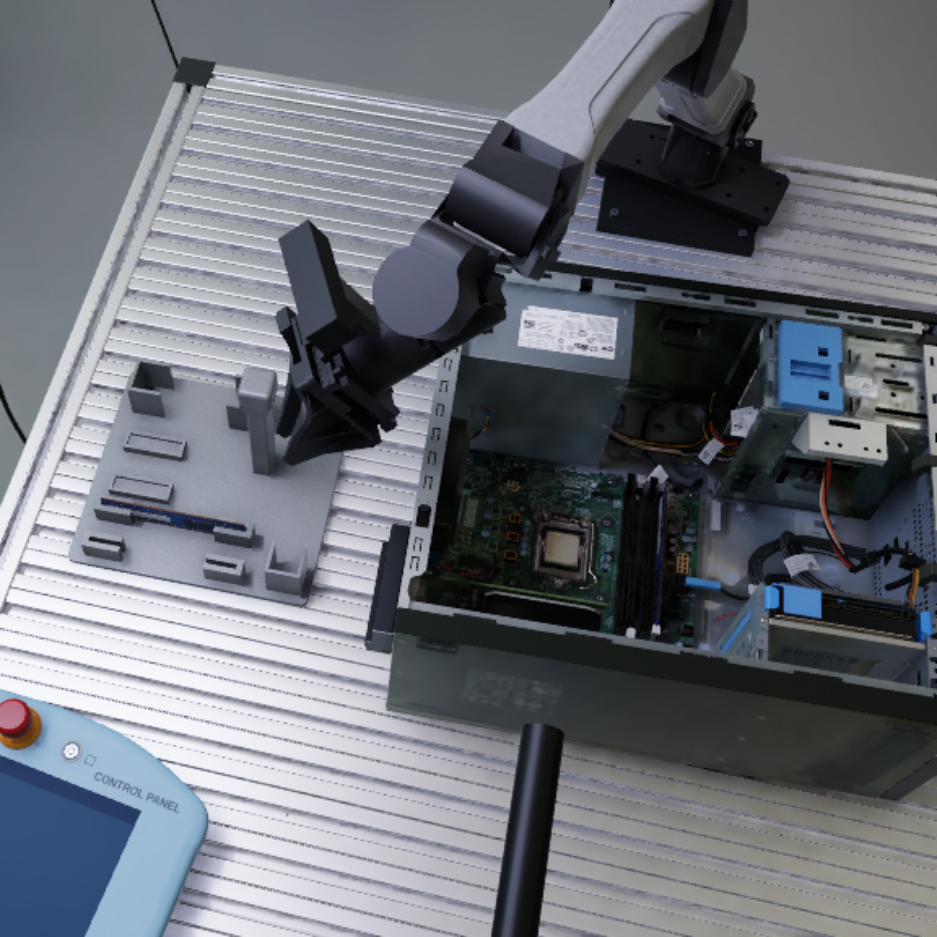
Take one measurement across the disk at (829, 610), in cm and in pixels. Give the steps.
Physical size ≈ 11.9 cm
Edge pixels: (764, 600), (931, 626)
Size in pixels = √((931 − 764)² + (626 − 600)²) = 169 px
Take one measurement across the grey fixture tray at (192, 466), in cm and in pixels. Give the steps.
Physical size ≈ 22.2 cm
Edge pixels: (102, 452), (333, 499)
Size in pixels = √((333 − 102)² + (499 − 452)²) = 236 px
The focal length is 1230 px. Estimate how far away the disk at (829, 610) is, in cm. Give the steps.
Distance = focal length × physical size / size in pixels = 1230 × 11.9 / 169 = 86.6 cm
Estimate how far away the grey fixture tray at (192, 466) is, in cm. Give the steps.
Distance = focal length × physical size / size in pixels = 1230 × 22.2 / 236 = 115.7 cm
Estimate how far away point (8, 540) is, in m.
1.140
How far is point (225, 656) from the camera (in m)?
1.077
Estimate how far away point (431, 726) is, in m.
1.036
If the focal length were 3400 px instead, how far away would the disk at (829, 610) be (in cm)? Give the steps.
Distance = focal length × physical size / size in pixels = 3400 × 11.9 / 169 = 239.4 cm
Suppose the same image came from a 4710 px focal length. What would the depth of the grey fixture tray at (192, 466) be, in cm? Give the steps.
Distance = focal length × physical size / size in pixels = 4710 × 22.2 / 236 = 443.1 cm
